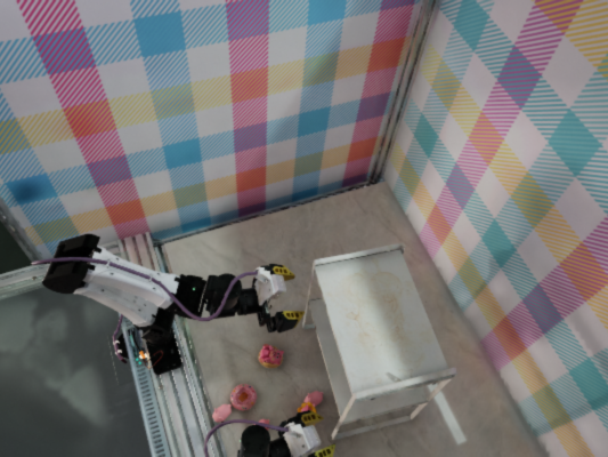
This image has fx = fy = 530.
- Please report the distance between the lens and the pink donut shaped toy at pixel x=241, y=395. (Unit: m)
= 1.30
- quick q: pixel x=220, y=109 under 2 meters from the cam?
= Yes
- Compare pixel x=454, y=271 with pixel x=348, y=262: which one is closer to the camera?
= pixel x=348, y=262
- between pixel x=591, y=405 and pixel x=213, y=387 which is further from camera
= pixel x=213, y=387
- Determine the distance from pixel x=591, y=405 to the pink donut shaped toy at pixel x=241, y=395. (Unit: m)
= 0.77
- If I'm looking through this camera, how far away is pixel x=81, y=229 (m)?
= 1.41
